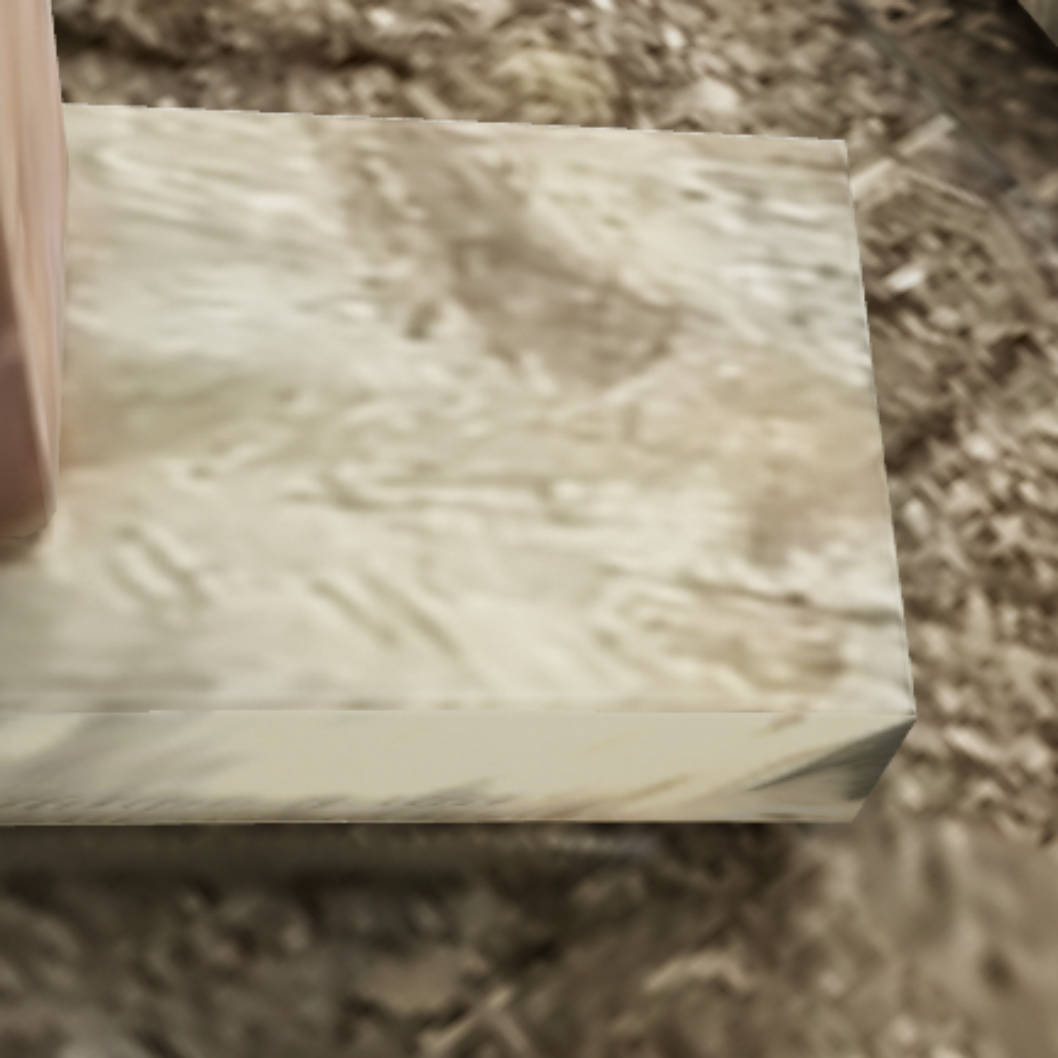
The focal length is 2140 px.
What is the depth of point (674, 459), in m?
0.258
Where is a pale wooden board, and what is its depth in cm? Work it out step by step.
Pixel: (542, 351)
Edges: (330, 115), (334, 822)
Apparent size = sqrt((334 - 330)^2 + (822 - 115)^2) = 707 px
Actual size: about 8.9 cm
Distance = focal length * actual size / apparent size = 2140 * 8.9 / 707 = 26.9 cm
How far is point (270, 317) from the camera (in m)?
0.258
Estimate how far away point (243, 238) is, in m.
0.263
